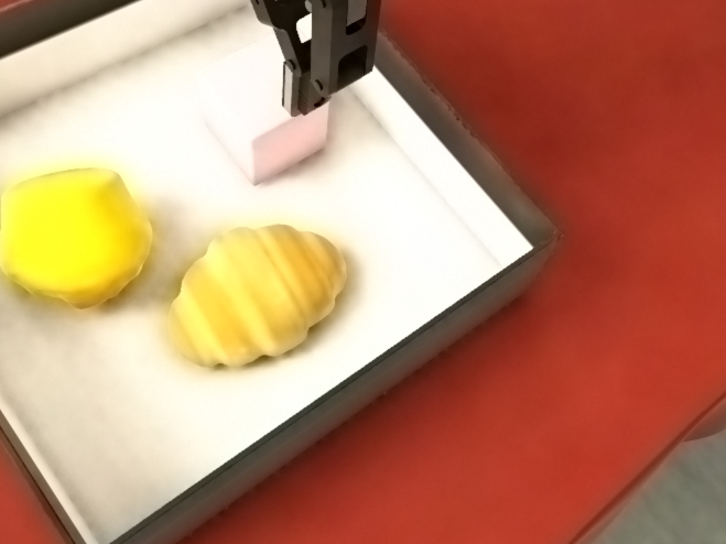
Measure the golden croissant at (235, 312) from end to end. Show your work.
Actual size ≈ 8.9 cm
Opposite edges: (190, 361), (313, 232)
Size in the image = √((313 − 190)² + (361 − 232)²) = 178 px
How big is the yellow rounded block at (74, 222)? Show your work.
Actual size ≈ 6.7 cm
Opposite edges: (74, 168), (74, 307)
Size in the image = 307 − 168 = 139 px
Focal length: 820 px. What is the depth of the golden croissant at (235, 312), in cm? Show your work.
Depth = focal length × actual size ÷ size in the image = 820 × 8.9 ÷ 178 = 41.0 cm
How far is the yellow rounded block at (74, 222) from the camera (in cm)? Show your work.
Depth = focal length × actual size ÷ size in the image = 820 × 6.7 ÷ 139 = 39.5 cm
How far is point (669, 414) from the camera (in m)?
0.450
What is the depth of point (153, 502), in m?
0.379
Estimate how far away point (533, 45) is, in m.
0.538
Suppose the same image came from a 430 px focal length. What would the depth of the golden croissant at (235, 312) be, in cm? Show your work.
Depth = focal length × actual size ÷ size in the image = 430 × 8.9 ÷ 178 = 21.5 cm
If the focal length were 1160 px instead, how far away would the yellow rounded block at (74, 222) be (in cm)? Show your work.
Depth = focal length × actual size ÷ size in the image = 1160 × 6.7 ÷ 139 = 55.9 cm
